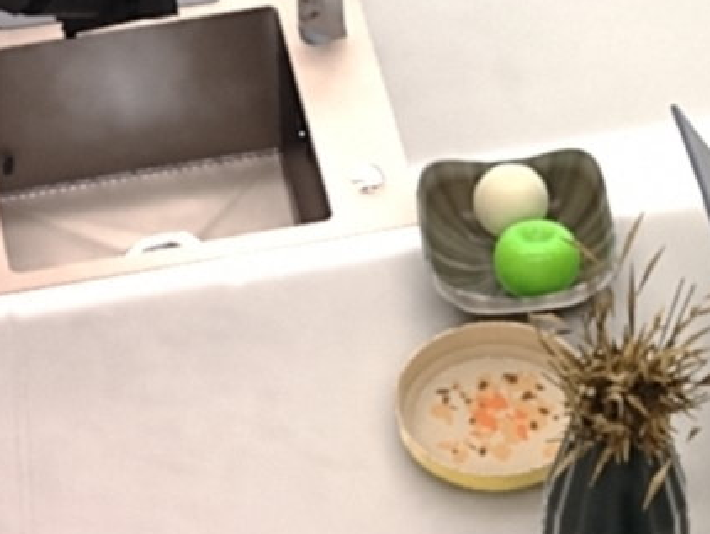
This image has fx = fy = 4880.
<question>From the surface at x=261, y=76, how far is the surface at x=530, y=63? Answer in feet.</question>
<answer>They're about 1.0 feet apart.</answer>
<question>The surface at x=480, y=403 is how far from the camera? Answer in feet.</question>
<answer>Roughly 14.4 feet from the viewpoint.</answer>
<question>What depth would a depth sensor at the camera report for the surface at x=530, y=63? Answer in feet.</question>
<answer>Approximately 15.4 feet.</answer>
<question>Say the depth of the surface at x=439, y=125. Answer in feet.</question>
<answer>About 15.2 feet from the camera.</answer>
